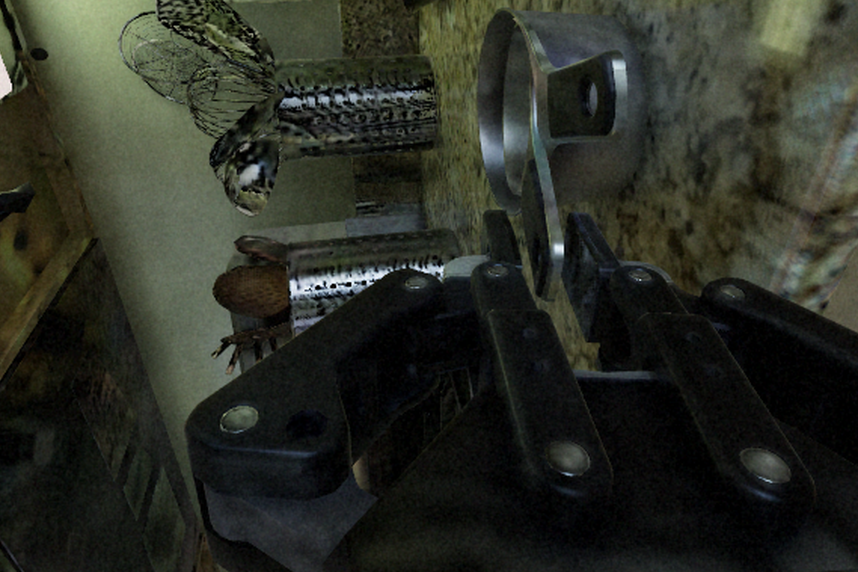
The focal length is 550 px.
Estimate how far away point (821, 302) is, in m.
0.168
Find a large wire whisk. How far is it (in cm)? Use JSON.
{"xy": [260, 80], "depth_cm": 65.4}
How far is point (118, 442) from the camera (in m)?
0.827
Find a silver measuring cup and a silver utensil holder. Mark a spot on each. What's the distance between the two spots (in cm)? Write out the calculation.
Silver measuring cup: at (542, 215), depth: about 16.8 cm
Silver utensil holder: at (317, 141), depth: about 63.2 cm
Difference in the image plane: about 19.8 cm
Depth difference = 63.2 - 16.8 = 46.4 cm
Distance = sqrt(difference in the image plane^2 + depth difference^2) = sqrt(19.8^2 + 46.4^2) = 50.4 cm
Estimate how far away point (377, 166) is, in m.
0.813
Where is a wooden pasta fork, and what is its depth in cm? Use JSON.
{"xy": [243, 338], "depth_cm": 65.1}
